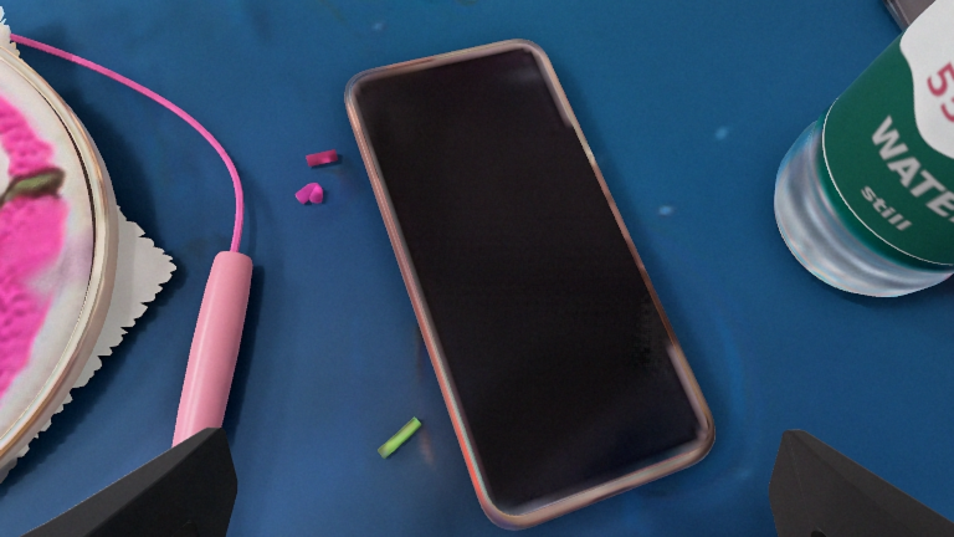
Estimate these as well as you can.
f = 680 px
Grasp planning: width of the black smartphone? 7.9cm
what's the real distance the pink yarn strand at x=66, y=55 to the black smartphone at x=502, y=241 16.8cm
Need the black smartphone's length. 16.3cm
Checking: how far is the pink punch needle from my camera right now? 20.6cm
What's the camera's distance to the green yarn snippet? 20.7cm
